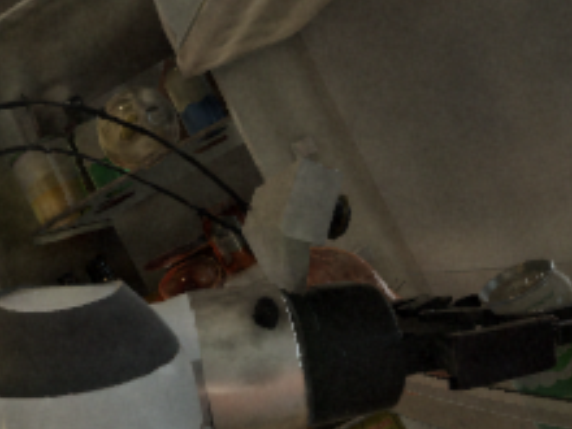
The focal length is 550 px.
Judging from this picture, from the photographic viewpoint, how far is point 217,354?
24.8 centimetres

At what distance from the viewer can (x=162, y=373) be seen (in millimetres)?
169

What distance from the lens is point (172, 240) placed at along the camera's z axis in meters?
1.247

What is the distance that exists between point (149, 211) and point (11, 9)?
0.640 metres

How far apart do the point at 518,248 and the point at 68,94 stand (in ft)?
3.189

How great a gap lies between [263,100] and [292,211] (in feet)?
1.080

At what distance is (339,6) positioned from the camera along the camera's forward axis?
47.2 centimetres

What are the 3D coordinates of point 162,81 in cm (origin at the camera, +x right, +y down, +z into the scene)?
(-22.0, -22.3, 93.2)

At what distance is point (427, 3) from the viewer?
37.9 centimetres

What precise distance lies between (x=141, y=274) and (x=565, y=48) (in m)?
1.108

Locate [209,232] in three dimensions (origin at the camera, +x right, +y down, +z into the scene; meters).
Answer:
(-0.121, 0.029, 0.866)

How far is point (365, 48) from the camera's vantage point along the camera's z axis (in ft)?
1.538

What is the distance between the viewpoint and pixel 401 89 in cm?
45.4

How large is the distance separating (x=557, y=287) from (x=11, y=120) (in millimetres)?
946

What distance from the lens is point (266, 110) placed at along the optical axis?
0.549 m

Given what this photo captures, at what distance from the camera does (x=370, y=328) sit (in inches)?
10.65

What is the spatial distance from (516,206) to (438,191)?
0.088 m

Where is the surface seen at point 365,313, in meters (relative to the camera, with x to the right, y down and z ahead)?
(0.039, 0.050, 0.276)
